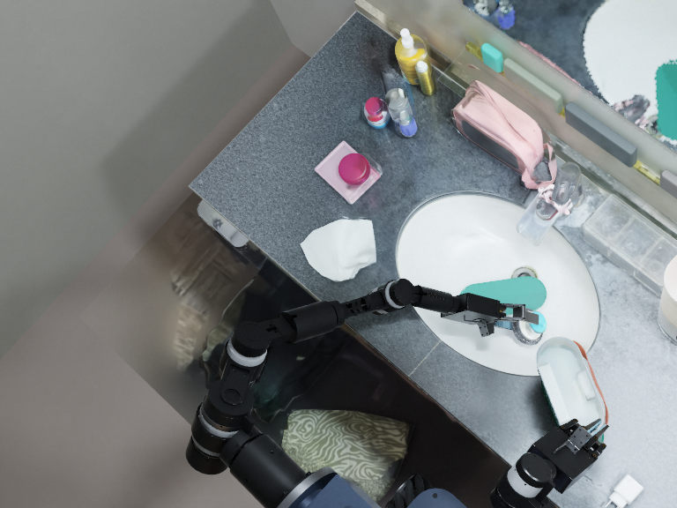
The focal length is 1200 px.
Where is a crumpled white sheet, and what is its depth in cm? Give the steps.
Location: (333, 250)
Edge pixels: (309, 264), (374, 236)
Apparent span = √((374 − 309)² + (264 − 236)²) = 71 px
Real span ≈ 16.3 cm
Depth = focal length × real span / apparent span = 1200 × 16.3 / 71 = 275.5 cm
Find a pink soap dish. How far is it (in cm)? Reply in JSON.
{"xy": [331, 174], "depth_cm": 280.6}
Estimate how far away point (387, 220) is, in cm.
274.5
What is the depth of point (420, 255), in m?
2.853
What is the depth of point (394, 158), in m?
2.788
